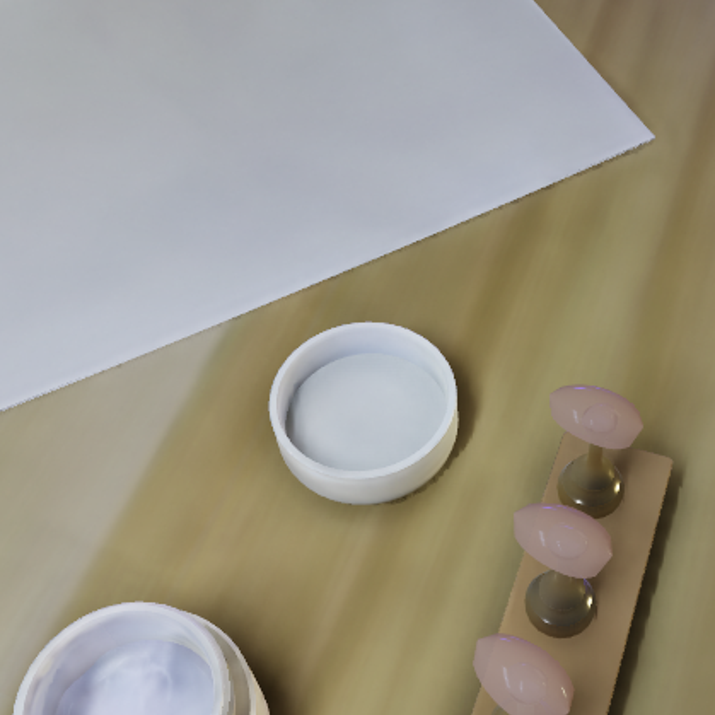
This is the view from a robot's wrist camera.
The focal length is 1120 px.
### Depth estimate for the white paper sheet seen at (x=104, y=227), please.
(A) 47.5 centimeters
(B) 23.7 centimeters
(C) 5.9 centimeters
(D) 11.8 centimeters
B

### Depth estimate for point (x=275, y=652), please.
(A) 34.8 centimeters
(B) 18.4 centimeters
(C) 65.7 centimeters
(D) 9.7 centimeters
B

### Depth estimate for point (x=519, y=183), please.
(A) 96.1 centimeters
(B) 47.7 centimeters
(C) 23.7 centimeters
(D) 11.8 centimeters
C

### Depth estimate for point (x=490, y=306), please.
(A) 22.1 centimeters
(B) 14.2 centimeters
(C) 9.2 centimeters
A

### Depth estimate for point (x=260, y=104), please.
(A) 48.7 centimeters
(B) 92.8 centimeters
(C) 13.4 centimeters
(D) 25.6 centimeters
D

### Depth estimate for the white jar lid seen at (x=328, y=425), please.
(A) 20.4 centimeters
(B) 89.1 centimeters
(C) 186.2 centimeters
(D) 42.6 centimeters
A

